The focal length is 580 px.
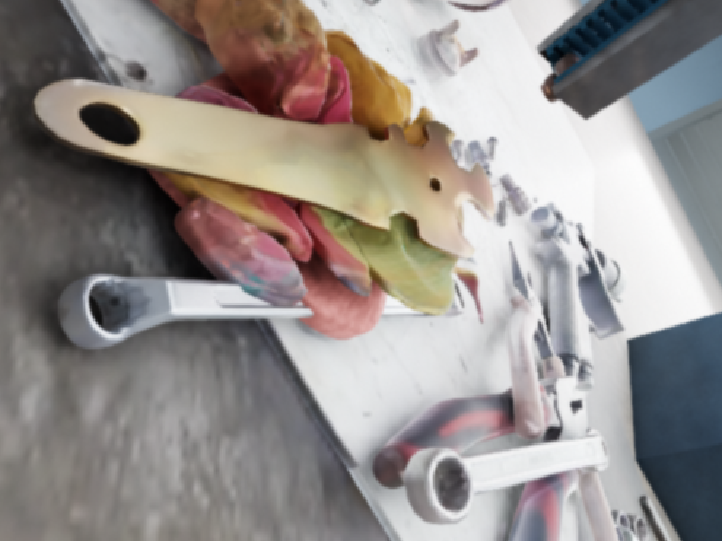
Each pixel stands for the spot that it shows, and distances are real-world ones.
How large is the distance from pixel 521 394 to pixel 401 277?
0.095 m

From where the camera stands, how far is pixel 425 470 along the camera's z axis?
0.537 ft

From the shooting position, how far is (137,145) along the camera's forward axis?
0.142m

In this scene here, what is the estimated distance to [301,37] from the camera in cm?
16.9

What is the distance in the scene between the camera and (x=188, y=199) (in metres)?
0.158

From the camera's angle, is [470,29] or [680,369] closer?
[680,369]

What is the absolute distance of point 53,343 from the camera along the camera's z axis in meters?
0.126

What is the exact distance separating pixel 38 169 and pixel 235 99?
6.1cm

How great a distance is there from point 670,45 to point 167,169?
5.52 inches

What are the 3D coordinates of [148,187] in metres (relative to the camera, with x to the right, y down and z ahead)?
(-0.061, -0.025, 0.163)

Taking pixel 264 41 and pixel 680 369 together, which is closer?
pixel 264 41

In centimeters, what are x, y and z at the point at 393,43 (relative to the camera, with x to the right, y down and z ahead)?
(2.0, -15.1, 36.9)

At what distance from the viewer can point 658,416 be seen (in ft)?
1.609

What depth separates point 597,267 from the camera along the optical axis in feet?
1.520

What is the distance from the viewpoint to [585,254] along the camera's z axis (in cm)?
47.0
